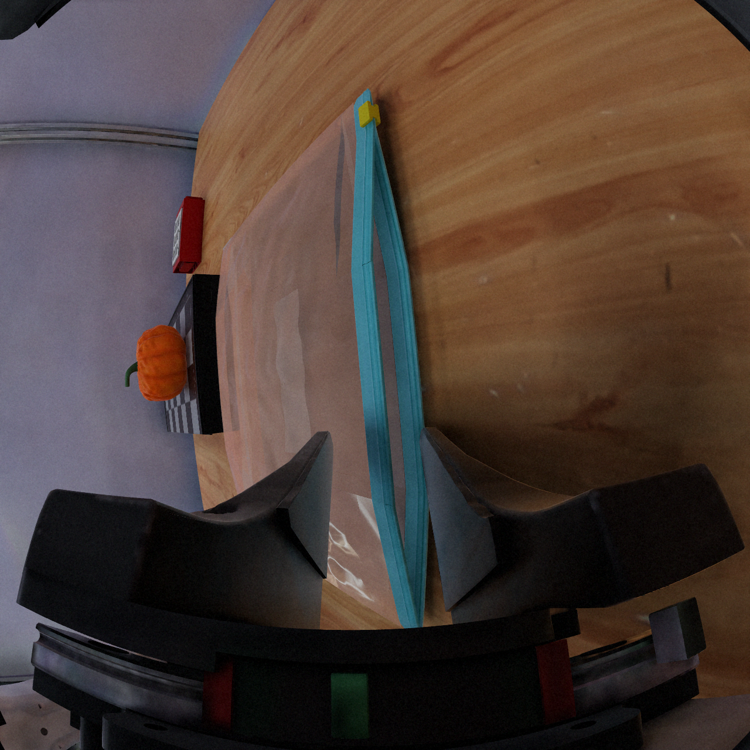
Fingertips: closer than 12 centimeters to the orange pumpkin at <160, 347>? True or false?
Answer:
False
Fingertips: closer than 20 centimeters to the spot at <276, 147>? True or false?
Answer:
False
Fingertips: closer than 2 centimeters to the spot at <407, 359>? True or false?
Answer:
False
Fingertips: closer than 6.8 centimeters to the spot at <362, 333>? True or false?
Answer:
True
